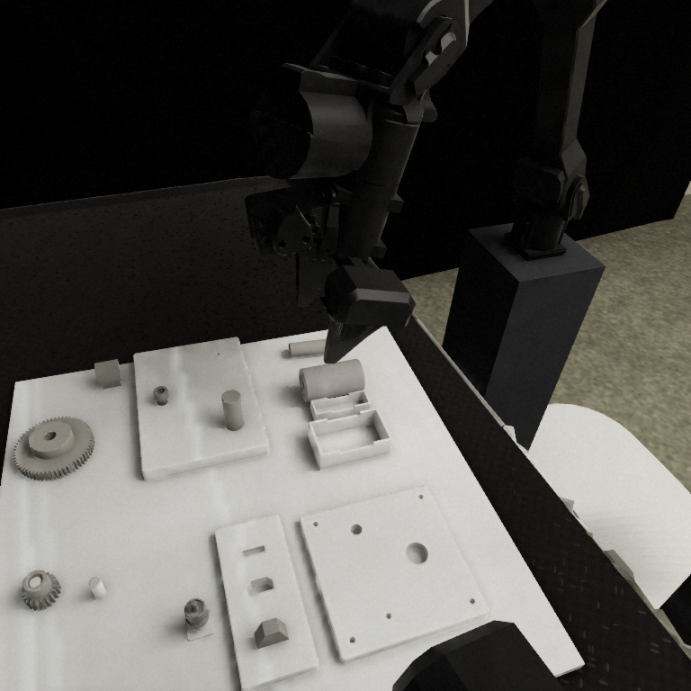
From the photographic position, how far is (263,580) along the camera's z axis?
1.356 feet

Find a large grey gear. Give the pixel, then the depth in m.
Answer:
(38, 460), 0.474 m

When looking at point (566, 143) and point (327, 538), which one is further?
point (566, 143)

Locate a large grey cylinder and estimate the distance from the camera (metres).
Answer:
[329, 382], 0.537 metres

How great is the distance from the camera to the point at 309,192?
451 mm

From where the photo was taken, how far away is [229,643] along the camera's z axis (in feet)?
1.256

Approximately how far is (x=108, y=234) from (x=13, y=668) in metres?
0.558

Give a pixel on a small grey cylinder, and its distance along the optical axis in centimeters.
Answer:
(310, 345), 59.4 centimeters

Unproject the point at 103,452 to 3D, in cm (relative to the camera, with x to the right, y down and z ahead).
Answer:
(-21.1, 9.3, 49.6)

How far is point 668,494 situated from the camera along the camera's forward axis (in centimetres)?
110.8

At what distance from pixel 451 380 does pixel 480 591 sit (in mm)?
229

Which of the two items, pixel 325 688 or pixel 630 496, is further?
pixel 630 496

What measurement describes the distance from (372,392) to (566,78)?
385 mm

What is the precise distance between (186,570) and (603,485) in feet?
3.082

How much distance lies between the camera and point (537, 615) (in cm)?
40.8

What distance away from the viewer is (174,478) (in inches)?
18.88

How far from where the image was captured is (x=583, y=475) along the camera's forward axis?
1130 mm

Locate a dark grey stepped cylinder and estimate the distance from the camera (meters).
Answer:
[193, 619], 0.369 meters

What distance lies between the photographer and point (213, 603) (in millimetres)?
403

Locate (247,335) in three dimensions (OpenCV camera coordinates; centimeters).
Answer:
(-10.9, -1.2, 63.4)

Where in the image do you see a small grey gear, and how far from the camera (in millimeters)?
(50, 591), 392 millimeters

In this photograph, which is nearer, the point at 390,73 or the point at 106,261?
the point at 390,73
